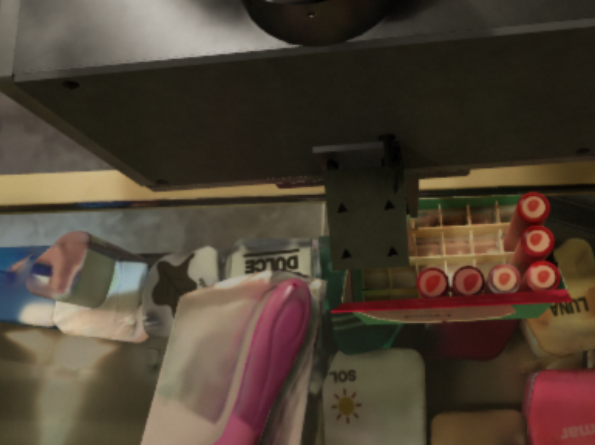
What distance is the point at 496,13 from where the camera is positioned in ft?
0.428

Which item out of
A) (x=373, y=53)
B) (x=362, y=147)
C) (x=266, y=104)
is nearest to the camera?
(x=373, y=53)

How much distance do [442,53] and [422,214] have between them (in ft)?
0.904

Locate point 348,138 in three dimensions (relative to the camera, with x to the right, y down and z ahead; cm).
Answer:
(1.6, -2.5, 18.2)

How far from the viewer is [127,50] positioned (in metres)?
0.150

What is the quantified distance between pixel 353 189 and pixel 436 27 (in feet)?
0.256

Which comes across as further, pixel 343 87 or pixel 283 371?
pixel 283 371

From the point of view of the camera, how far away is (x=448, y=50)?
0.135 meters

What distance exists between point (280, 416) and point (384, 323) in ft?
0.296

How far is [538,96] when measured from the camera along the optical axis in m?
0.155

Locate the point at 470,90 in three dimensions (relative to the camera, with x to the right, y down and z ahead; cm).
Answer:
(4.5, -3.4, 15.2)

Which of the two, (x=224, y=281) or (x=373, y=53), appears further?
(x=224, y=281)

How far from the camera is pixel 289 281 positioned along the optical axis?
0.390m

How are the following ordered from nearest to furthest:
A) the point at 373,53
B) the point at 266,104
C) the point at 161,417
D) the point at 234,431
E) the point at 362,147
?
the point at 373,53 < the point at 266,104 < the point at 362,147 < the point at 234,431 < the point at 161,417

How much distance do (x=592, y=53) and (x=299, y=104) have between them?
0.241 feet

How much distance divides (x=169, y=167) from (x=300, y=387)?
0.226 m

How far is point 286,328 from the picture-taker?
1.247 feet

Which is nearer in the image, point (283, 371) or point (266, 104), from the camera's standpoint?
point (266, 104)

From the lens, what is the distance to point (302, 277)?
41.0cm

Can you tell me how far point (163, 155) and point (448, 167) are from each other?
0.095 meters

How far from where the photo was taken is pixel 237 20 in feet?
0.476

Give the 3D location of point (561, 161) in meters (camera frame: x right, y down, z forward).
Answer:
(0.090, -0.021, 0.198)

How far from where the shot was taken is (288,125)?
0.175m
